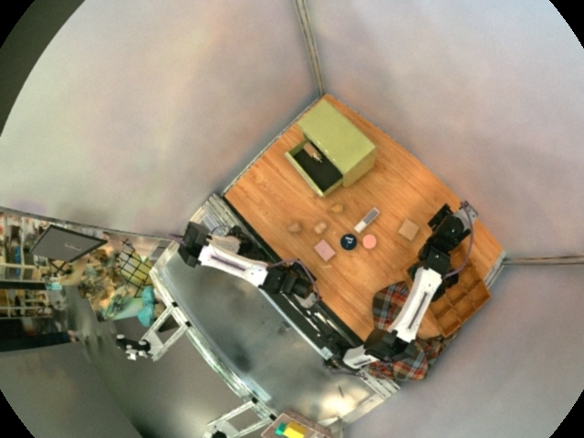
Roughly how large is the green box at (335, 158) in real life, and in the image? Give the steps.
Physical size ~ 32.1 cm
Endpoints: (301, 118), (355, 181)
Apparent size = sqrt((355 - 301)**2 + (181 - 118)**2) = 83 px
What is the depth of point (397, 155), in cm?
89.7
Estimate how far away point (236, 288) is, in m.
0.96
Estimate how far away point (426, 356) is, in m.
0.66
